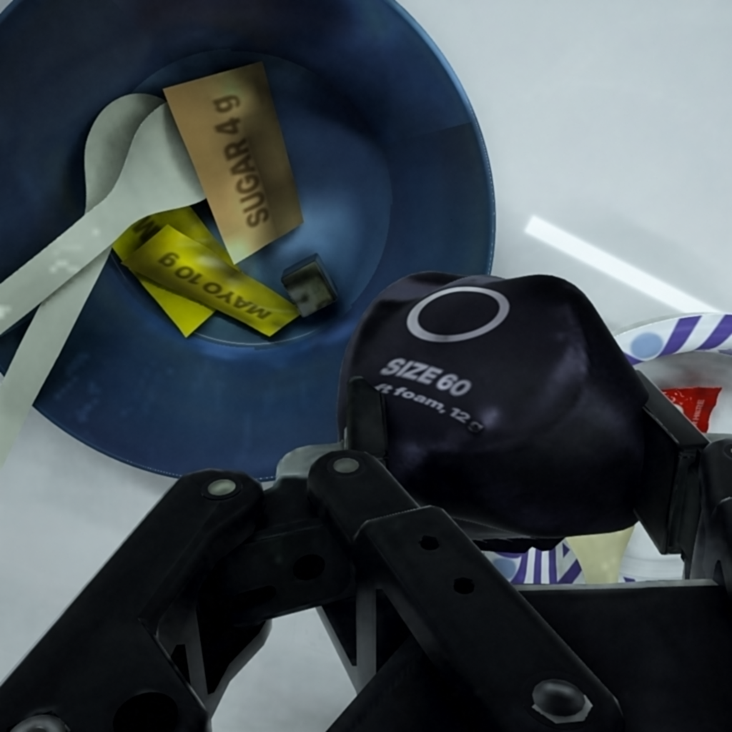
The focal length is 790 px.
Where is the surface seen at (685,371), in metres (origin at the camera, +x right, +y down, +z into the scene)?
(0.120, 0.002, 0.298)

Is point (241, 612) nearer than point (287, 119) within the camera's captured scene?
Yes

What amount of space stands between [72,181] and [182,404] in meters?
0.092

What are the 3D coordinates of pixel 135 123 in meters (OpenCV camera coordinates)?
(-0.086, -0.090, 0.295)

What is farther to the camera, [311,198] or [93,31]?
[311,198]

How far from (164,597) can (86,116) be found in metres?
0.236

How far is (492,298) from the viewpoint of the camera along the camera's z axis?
0.505 feet

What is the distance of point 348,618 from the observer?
124 millimetres

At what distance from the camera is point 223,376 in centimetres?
31.5

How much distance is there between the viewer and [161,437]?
287 millimetres

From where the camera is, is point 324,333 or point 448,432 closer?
point 448,432

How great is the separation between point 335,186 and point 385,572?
0.769ft

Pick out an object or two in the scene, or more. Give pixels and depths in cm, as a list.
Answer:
- brown packet (245,185): 29.7 cm
- small dark block (307,283): 30.4 cm
- cream spoon (144,176): 28.5 cm
- yellow packet (235,290): 31.1 cm

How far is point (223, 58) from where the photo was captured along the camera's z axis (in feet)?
0.956

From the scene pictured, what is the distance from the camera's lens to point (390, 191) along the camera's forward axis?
1.007 ft

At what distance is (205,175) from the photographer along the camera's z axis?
292 mm

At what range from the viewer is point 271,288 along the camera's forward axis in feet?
1.055

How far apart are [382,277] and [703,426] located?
0.445 ft
